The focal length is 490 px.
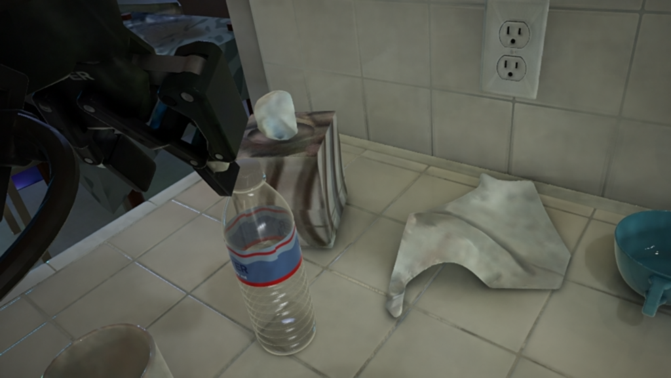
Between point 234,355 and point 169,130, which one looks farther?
point 234,355

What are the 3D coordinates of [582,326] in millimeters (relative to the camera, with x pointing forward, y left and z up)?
(448, -228, -127)

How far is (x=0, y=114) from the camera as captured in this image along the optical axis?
4.09 inches

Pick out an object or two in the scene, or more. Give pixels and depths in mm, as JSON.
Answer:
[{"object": "crumpled cloth", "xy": [513, 230], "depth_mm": 549}, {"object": "clear water bottle", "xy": [277, 294], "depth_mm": 416}]

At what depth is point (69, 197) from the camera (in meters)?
0.089

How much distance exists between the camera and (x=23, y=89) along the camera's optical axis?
119 millimetres

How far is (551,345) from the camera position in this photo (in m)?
0.436

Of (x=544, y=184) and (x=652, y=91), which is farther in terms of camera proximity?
(x=544, y=184)

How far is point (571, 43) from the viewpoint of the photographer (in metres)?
0.513

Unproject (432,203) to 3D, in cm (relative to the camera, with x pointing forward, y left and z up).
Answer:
(63.1, -12.6, -1.9)

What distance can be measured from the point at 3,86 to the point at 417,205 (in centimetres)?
55.2

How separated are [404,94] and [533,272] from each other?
0.985 feet

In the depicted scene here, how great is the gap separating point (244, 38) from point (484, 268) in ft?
1.852

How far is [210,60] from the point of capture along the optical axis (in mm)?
205

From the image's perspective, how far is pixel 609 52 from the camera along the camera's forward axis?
1.622 feet

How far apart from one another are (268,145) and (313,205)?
0.276ft

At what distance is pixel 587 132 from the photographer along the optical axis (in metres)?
0.551

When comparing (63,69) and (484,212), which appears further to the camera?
(484,212)
